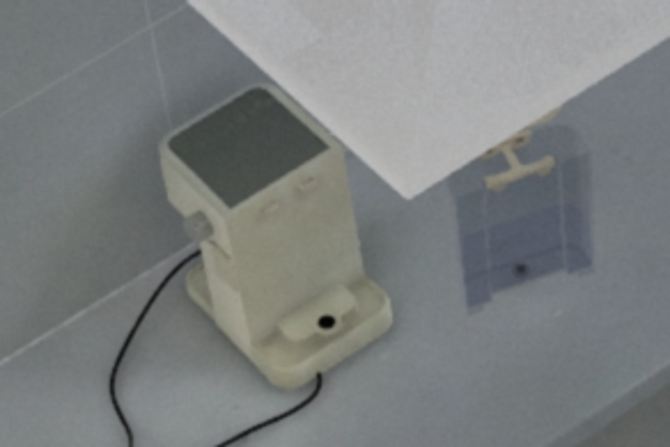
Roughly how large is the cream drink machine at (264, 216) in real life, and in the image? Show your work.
True size ≈ 37.8 cm
Edges: (227, 96), (314, 377)
Size in pixels = √((314 − 227)² + (377 − 96)²) = 294 px
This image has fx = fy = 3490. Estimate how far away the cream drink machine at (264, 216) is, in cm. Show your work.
Distance from the camera = focal length × true size ÷ size in pixels = 3490 × 37.8 ÷ 294 = 448.7 cm
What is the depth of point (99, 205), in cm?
452.1
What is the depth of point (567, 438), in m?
4.402
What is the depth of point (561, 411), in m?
4.410
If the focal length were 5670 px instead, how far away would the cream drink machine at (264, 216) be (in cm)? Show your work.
Distance from the camera = focal length × true size ÷ size in pixels = 5670 × 37.8 ÷ 294 = 729.0 cm
